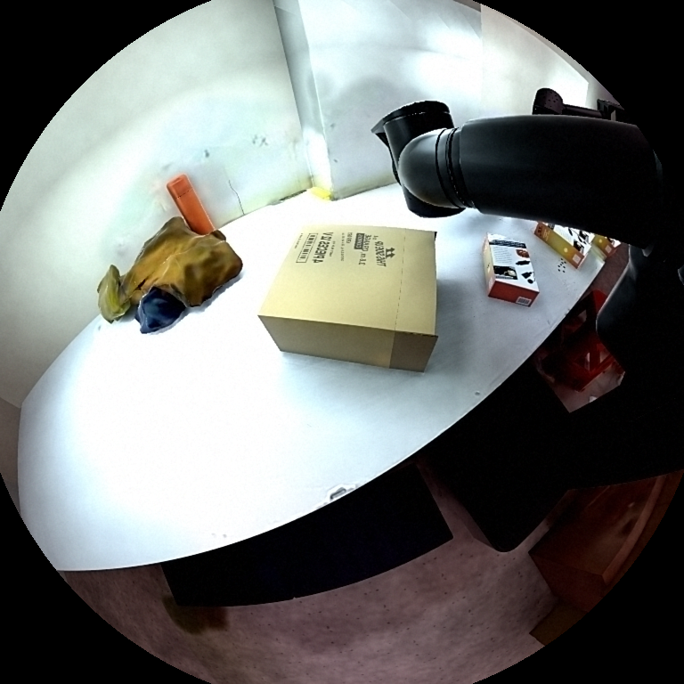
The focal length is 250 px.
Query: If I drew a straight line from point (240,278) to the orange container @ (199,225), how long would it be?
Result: 25.5 cm
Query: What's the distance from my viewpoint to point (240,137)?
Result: 50.8 cm
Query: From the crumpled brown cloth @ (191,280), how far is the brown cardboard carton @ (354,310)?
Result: 39.2 cm
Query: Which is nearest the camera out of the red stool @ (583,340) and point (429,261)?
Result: point (429,261)
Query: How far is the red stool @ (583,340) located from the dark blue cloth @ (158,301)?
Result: 158.5 cm
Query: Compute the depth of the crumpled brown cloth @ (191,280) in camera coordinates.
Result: 47.5 cm
